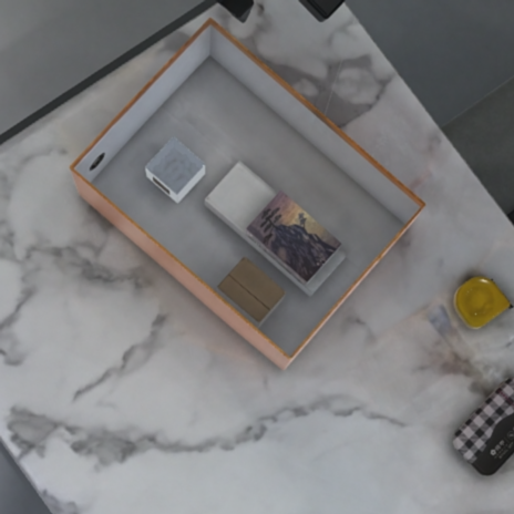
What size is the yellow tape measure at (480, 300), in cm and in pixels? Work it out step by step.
True size ≈ 5.0 cm
Opposite edges: (459, 317), (498, 288)
Apparent size = √((498 − 459)² + (317 − 288)²) = 49 px
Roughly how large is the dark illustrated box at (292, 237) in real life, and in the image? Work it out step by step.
True size ≈ 8.3 cm
Opposite edges: (262, 210), (323, 264)
Apparent size = √((323 − 262)² + (264 − 210)²) = 81 px
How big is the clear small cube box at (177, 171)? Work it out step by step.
True size ≈ 5.2 cm
Opposite edges: (157, 153), (193, 186)
Apparent size = √((193 − 157)² + (186 − 153)²) = 49 px
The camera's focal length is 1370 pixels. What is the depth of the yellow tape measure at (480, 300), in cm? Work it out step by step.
Distance = focal length × true size / apparent size = 1370 × 5.0 / 49 = 139.8 cm
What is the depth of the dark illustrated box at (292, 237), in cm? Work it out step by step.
Distance = focal length × true size / apparent size = 1370 × 8.3 / 81 = 140.4 cm
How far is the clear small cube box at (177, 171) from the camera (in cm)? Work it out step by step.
Distance = focal length × true size / apparent size = 1370 × 5.2 / 49 = 145.4 cm
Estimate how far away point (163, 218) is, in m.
1.417
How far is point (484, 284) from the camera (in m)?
1.426
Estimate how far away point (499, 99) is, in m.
1.685
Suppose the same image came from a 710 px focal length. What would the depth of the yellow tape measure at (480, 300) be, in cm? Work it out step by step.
Distance = focal length × true size / apparent size = 710 × 5.0 / 49 = 72.4 cm
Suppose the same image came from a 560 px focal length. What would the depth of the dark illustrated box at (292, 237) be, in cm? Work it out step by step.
Distance = focal length × true size / apparent size = 560 × 8.3 / 81 = 57.4 cm
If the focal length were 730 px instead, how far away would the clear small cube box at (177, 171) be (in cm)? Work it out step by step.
Distance = focal length × true size / apparent size = 730 × 5.2 / 49 = 77.5 cm
